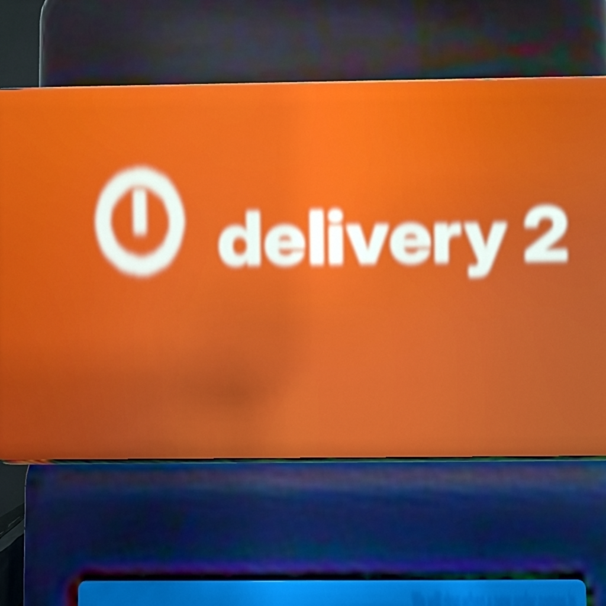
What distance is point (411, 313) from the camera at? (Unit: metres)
Roughly 0.065 metres.
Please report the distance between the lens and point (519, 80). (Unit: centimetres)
Close to 6.6 centimetres.
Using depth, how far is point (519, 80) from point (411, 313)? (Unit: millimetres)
Close to 29 millimetres.
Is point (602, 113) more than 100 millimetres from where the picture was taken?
no
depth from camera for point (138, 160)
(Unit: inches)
2.6 inches, roughly.
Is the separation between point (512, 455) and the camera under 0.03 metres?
no
